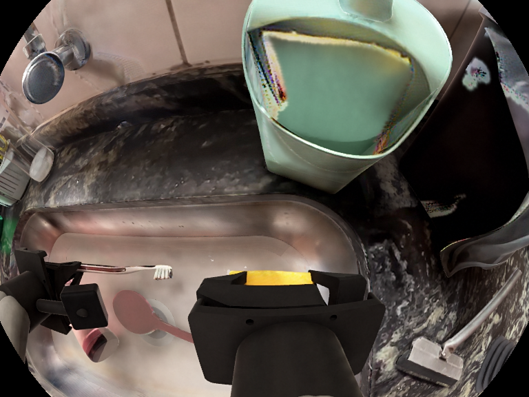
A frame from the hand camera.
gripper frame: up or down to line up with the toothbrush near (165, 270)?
down

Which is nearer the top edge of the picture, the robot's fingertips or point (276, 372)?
the robot's fingertips

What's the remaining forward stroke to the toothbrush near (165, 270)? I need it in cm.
4.7

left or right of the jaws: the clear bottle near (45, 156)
left

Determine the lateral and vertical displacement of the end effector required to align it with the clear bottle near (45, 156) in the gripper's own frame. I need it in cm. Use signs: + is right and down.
[-36.7, -14.4]

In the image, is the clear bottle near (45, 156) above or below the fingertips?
above

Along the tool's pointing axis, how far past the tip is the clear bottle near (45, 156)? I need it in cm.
0.7

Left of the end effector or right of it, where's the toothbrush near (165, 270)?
left

